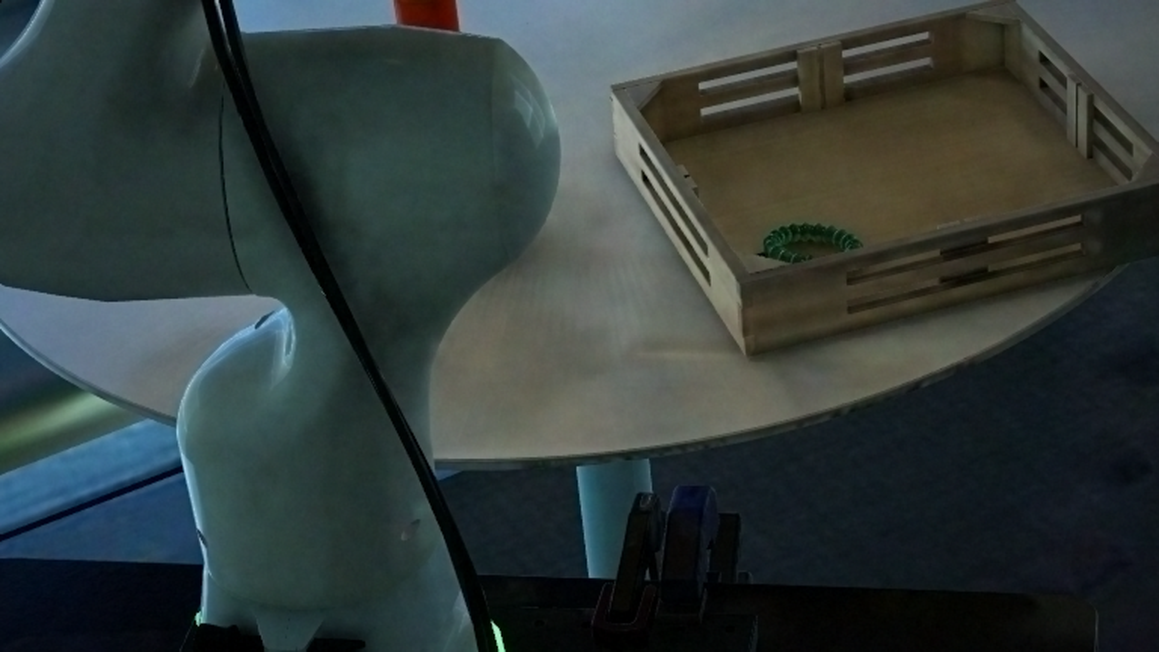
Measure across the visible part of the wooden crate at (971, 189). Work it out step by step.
True size ≈ 31.7 cm
Edges: (661, 224), (1135, 119)
Size in the image = √((1135 − 661)² + (224 − 119)²) = 485 px
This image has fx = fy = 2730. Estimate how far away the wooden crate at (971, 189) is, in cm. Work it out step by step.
Depth = focal length × true size ÷ size in the image = 2730 × 31.7 ÷ 485 = 178.4 cm
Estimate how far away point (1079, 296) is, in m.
1.715
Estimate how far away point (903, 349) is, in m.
1.683
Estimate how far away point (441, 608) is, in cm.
123.4
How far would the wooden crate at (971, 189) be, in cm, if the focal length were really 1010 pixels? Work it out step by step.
Depth = focal length × true size ÷ size in the image = 1010 × 31.7 ÷ 485 = 66.0 cm
